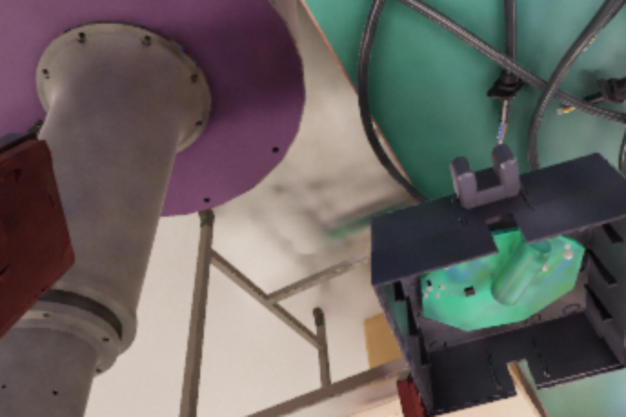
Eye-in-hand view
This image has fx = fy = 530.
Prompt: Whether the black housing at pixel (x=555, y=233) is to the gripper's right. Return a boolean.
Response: true

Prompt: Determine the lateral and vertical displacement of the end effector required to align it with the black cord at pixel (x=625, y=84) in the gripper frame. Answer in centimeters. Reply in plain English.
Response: You'd move 14.0 centimetres to the right and 2.6 centimetres down.

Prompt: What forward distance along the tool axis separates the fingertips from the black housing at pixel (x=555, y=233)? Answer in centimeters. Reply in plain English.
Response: Close to 4.3 centimetres.

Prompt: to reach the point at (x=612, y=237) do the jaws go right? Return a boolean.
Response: true

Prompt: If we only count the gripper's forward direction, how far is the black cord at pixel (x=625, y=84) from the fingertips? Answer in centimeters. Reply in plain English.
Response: Looks like 21.1 centimetres.

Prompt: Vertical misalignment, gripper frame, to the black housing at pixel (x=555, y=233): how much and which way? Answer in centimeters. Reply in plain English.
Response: Go 2.8 centimetres down.

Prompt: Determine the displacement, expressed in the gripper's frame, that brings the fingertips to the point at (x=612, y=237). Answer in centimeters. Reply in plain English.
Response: The hand-frame displacement from the fingertips to the point at (x=612, y=237) is 7.1 centimetres to the right, 3.9 centimetres down and 6.2 centimetres forward.

